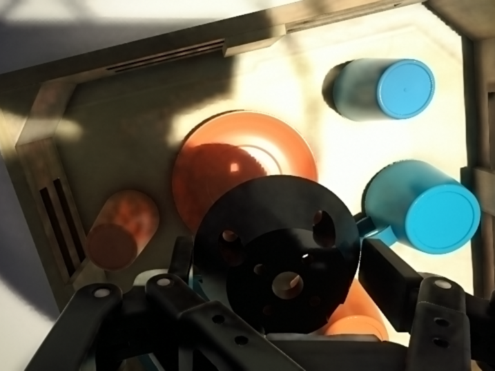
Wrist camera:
Vertical misalignment, gripper frame, to the blue cup near (437, 205): how much and which way, in mm?
=> up by 5 millimeters
What side-to-side motion aligns the claw with the blue cup near (437, 205), in mm?
=> right by 104 millimeters
Is the small orange cup near (124, 228) positioned to the left or right of the gripper in this frame?
=> left
